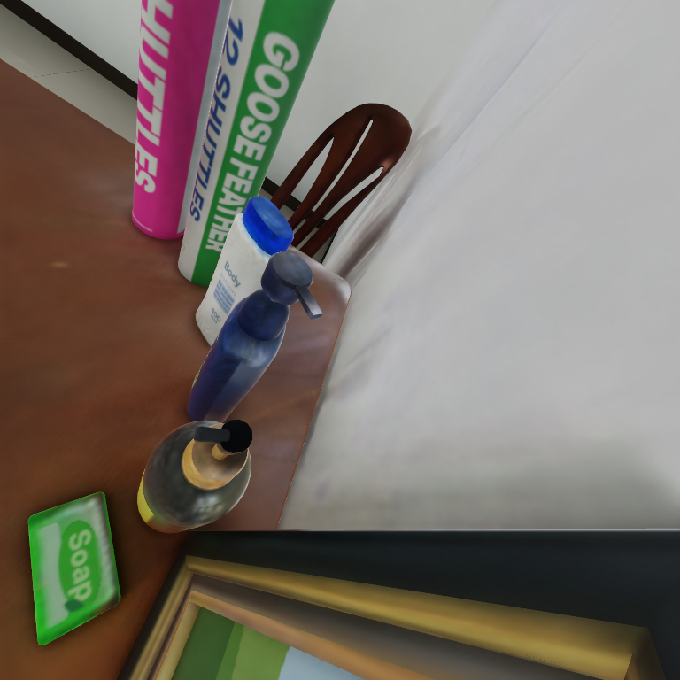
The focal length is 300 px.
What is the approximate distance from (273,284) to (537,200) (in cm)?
22.0

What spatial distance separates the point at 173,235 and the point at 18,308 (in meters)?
0.198

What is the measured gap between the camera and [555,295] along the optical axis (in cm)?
17.5

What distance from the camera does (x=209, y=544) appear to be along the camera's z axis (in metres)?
0.232

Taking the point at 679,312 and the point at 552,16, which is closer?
the point at 679,312

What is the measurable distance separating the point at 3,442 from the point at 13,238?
0.751 ft

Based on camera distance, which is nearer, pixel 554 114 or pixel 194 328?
pixel 554 114

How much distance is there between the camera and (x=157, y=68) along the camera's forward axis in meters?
0.280

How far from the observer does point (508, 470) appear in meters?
0.144

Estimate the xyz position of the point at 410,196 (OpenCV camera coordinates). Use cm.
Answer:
(15.2, -31.0, 64.5)

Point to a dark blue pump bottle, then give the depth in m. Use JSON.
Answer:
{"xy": [243, 358], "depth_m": 0.220}

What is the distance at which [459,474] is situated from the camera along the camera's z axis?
0.168 m

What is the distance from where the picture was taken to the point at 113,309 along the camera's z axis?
1.149 ft

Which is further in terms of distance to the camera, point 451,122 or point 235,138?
point 451,122

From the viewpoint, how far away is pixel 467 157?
1.466ft

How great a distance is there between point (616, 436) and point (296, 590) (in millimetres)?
156

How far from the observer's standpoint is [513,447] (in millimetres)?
148

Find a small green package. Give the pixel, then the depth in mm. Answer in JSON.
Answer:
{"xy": [85, 567], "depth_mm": 226}

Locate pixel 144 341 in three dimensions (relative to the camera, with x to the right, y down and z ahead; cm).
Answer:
(-22.9, 0.2, 35.1)
